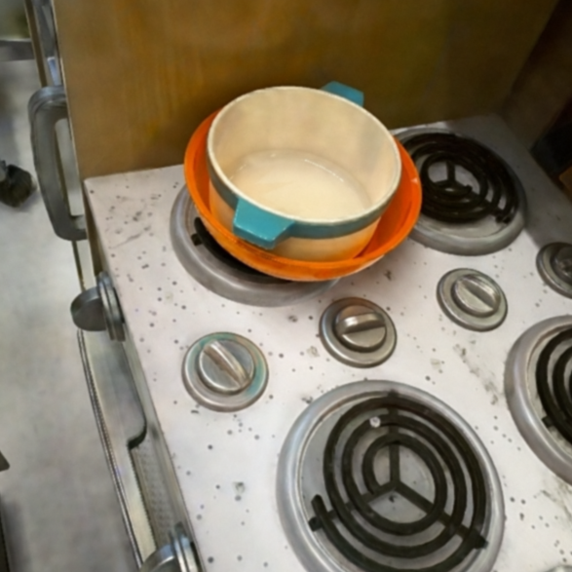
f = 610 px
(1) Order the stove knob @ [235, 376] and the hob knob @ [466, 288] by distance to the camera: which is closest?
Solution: the stove knob
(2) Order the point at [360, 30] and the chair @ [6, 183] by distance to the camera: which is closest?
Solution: the point at [360, 30]
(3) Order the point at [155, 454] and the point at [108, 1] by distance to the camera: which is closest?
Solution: the point at [108, 1]
